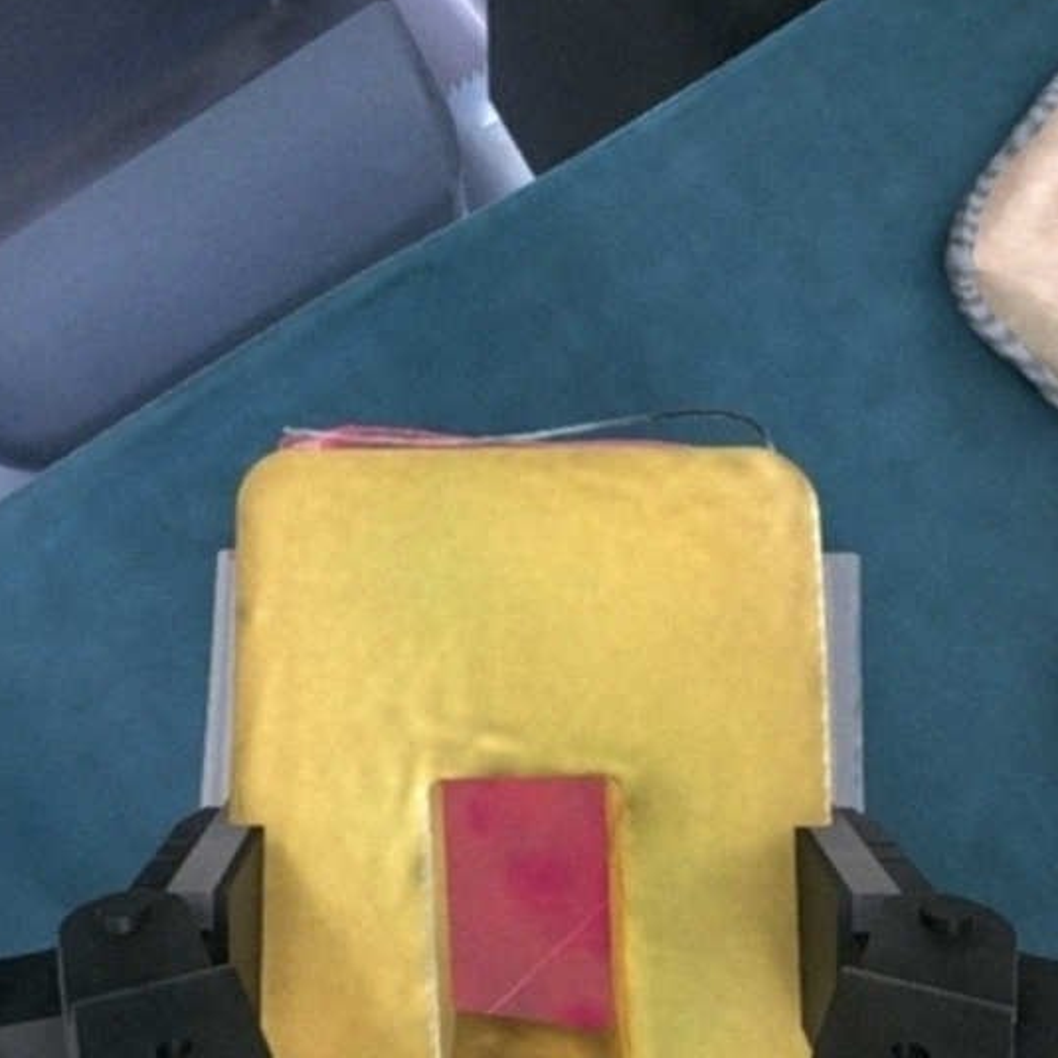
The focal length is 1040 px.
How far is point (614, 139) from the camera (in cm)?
23.6
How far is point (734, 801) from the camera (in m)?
0.122
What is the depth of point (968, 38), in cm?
23.8
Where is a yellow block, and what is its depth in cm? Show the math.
Position in the image: (477, 562)
Edge pixels: (231, 752), (828, 752)
Size in the image = 828 - 231 = 597 px
Actual size: about 7.1 cm
Distance = focal length * actual size / size in the image = 1040 * 7.1 / 597 = 12.4 cm
